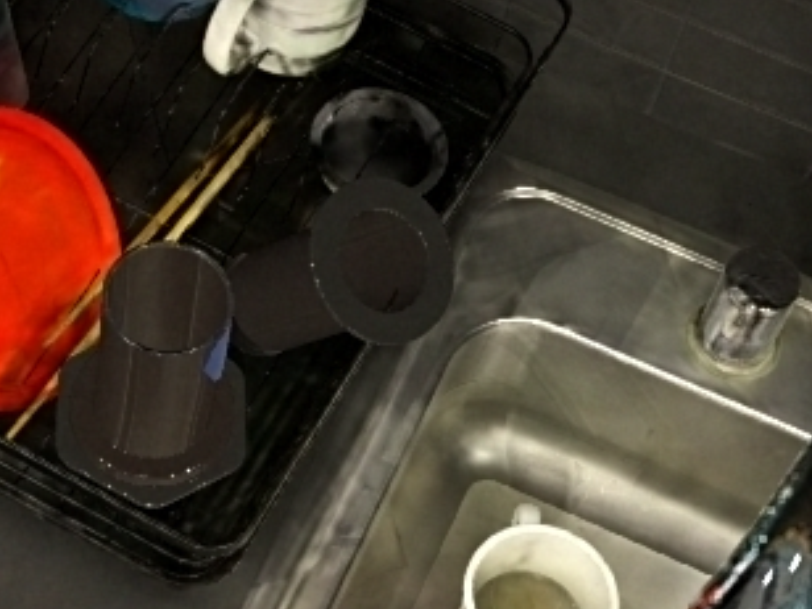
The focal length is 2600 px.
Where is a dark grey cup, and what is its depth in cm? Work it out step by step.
Location: (162, 396)
Opposite edges: (58, 374), (242, 374)
Size in the image = 242 − 58 = 184 px
True size ≈ 9.6 cm
Distance from the camera = focal length × true size ÷ size in the image = 2600 × 9.6 ÷ 184 = 135.7 cm
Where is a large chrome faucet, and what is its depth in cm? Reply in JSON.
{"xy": [786, 547], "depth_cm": 116.7}
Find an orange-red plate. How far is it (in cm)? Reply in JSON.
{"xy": [3, 180], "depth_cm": 135.0}
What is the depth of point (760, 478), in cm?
147.9
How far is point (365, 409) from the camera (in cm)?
140.8
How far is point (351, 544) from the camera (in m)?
1.375
